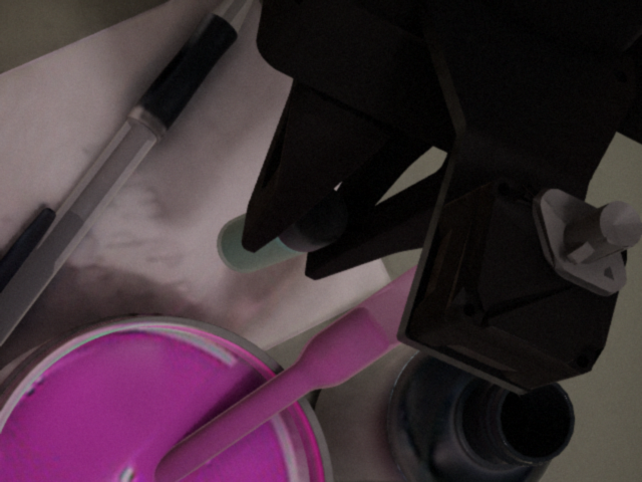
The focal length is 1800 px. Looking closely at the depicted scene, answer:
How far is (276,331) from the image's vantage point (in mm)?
530

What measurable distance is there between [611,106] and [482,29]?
2.8 cm

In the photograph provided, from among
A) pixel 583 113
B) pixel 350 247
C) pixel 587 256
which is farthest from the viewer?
pixel 350 247

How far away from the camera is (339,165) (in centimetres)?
36.2

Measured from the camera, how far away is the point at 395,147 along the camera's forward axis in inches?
16.08

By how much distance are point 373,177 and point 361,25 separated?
0.086 meters

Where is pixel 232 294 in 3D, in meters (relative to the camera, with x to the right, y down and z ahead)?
(-0.026, 0.016, 0.527)

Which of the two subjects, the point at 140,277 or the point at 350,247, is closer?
the point at 350,247

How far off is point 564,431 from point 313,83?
15.0cm

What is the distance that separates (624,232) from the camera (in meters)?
0.274

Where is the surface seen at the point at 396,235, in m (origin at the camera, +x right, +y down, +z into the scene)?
(0.016, -0.001, 0.384)

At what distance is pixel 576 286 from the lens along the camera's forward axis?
0.283 m

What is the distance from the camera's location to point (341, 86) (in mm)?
341

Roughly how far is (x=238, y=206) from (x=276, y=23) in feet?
0.655

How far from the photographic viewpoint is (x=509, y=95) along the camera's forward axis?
0.316 meters

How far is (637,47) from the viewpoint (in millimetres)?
353

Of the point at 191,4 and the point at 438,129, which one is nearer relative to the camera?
the point at 438,129
